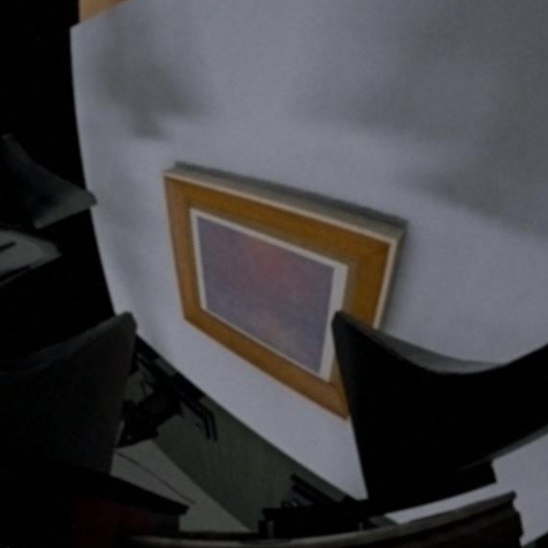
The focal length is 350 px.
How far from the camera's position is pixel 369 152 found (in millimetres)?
208

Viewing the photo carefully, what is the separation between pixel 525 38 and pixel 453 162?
8.6 centimetres

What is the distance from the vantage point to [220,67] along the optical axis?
0.821 ft

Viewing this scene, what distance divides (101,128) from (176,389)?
1.528 feet

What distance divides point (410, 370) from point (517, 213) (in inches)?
5.66

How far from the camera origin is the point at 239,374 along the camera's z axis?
43.8 cm

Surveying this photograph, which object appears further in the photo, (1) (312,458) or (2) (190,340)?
(2) (190,340)

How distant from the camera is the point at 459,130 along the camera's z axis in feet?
0.542

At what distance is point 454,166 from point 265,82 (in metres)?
0.148

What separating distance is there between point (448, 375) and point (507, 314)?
0.550ft

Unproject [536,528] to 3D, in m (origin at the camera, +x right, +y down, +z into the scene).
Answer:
(0.275, 0.267, 0.219)

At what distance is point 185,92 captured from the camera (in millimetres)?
288

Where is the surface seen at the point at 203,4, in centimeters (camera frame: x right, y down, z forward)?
(-5.8, -22.9, 22.9)

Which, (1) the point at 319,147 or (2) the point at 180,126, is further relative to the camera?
(2) the point at 180,126

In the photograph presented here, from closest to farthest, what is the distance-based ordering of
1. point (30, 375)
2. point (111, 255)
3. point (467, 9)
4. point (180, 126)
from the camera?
1. point (30, 375)
2. point (467, 9)
3. point (180, 126)
4. point (111, 255)

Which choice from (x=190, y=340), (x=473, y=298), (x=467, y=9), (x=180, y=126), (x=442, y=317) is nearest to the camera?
(x=467, y=9)

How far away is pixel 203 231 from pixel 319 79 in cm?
19.4

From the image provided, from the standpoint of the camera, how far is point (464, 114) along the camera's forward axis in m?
0.159

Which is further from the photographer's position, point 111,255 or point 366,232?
point 111,255

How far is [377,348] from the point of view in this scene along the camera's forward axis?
10.2 cm

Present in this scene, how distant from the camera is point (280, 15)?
0.197m

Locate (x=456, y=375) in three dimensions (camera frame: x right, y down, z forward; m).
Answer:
(0.038, 0.021, 0.063)

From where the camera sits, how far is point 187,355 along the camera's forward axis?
1.716 ft
